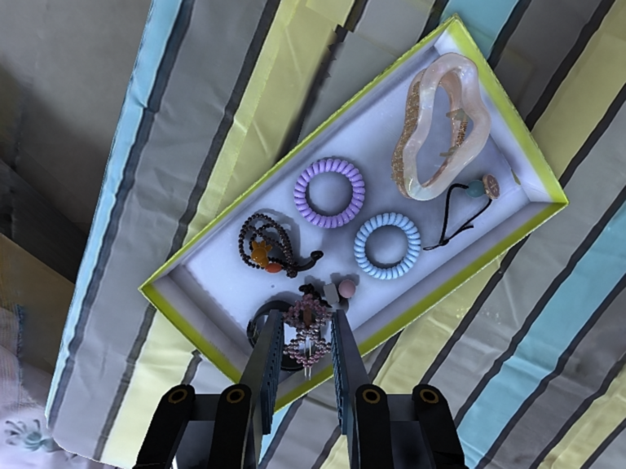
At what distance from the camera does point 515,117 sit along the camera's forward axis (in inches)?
7.12

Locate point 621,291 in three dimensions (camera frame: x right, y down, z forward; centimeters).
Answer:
(28.0, 5.2, 24.8)

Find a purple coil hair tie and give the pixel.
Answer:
(324,221)

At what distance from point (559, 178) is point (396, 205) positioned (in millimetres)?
135

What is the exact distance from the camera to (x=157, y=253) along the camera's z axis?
0.232 metres

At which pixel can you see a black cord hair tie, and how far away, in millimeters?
(474, 189), 208 millimeters

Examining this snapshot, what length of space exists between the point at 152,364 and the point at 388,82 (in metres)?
0.317

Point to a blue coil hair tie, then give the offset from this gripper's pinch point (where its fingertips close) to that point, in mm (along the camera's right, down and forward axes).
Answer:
[412, 247], offset (84, -46, 60)

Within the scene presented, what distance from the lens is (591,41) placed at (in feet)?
0.650

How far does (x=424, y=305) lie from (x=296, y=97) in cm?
18.8

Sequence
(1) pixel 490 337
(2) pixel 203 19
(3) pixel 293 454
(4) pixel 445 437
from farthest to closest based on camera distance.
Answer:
(3) pixel 293 454
(1) pixel 490 337
(2) pixel 203 19
(4) pixel 445 437

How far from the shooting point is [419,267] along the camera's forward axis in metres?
0.236

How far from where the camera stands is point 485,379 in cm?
26.8

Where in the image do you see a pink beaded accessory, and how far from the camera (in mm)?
(307, 322), 160 mm

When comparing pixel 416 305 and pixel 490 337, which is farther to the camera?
pixel 490 337

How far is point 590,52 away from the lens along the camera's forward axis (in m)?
0.200

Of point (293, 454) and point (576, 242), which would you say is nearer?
point (576, 242)

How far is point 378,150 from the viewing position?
0.213 meters

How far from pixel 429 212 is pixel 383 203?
0.040 m

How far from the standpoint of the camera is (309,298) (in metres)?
0.152

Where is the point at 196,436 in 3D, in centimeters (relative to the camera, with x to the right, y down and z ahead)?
(-4.0, 6.9, 9.3)

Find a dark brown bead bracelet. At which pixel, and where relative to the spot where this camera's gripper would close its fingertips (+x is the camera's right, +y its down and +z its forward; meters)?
(290, 266), offset (-0.015, -0.031, 0.057)
